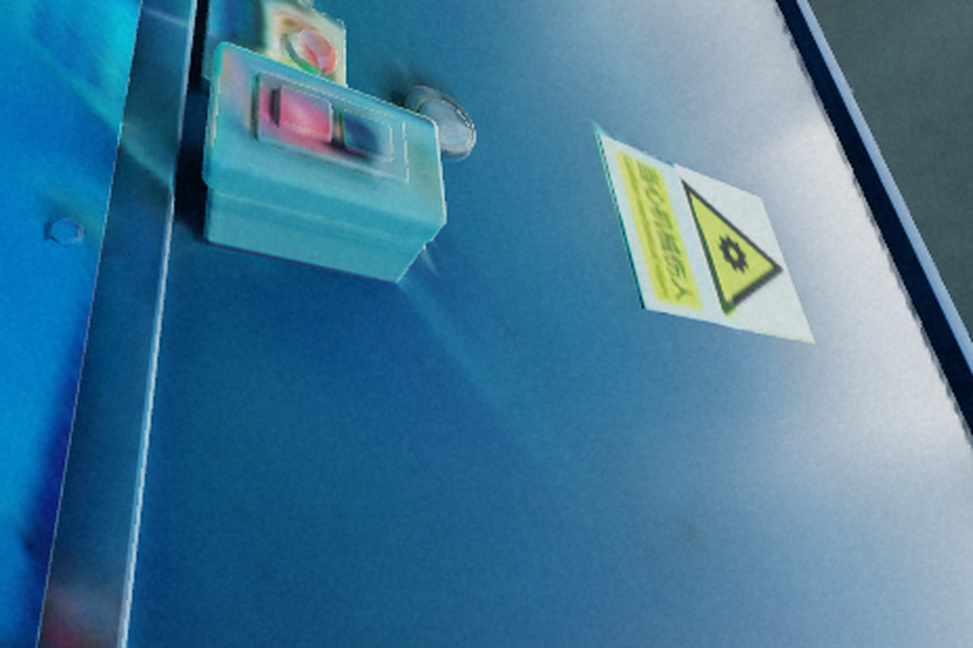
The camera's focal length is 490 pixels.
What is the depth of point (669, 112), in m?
0.448
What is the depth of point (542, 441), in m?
0.257
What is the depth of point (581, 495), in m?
0.257
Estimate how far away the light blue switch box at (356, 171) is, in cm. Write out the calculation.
True size ≈ 9.4 cm
Edge pixels: (205, 143), (444, 188)
Size in pixels = √((444 − 205)² + (188 − 143)²) = 243 px
Distance = focal length × true size ÷ size in pixels = 490 × 9.4 ÷ 243 = 19.0 cm
